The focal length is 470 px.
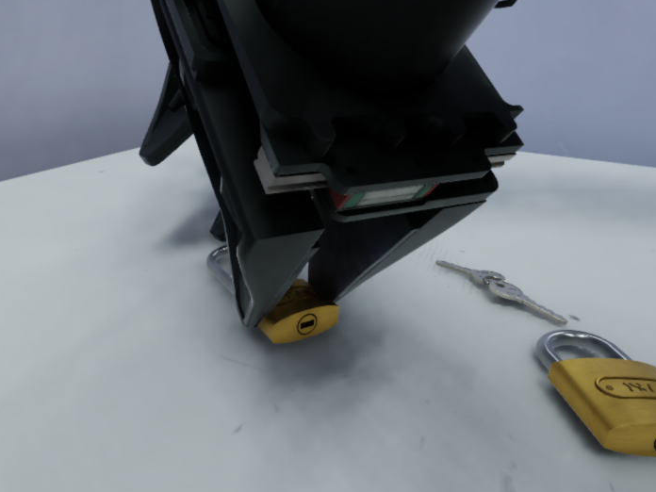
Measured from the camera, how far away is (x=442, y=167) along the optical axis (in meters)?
0.122

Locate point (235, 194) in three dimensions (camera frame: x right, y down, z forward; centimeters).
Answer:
(-2.3, -1.3, 11.5)

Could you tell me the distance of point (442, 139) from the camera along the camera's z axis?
125mm

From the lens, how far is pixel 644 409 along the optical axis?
0.480 feet

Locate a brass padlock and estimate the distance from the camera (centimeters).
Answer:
(608, 393), 15.2 centimeters

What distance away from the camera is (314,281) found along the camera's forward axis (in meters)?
0.197

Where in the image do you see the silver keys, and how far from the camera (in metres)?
[496,280], 0.236 metres

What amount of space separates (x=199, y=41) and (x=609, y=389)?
6.26 inches

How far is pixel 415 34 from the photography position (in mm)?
104

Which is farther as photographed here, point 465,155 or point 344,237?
point 344,237

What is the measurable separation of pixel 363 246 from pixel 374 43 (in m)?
0.077

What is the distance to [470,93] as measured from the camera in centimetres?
13.4

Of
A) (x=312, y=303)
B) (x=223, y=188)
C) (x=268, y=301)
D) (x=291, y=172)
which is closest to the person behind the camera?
(x=291, y=172)

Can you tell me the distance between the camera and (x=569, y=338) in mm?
192

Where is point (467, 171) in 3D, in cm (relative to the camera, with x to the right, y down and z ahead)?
(3.5, -1.9, 12.5)

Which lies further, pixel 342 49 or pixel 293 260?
pixel 293 260

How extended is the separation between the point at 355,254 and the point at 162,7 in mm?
102

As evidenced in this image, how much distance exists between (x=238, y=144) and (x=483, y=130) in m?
0.069

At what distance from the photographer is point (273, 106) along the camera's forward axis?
9.9 centimetres
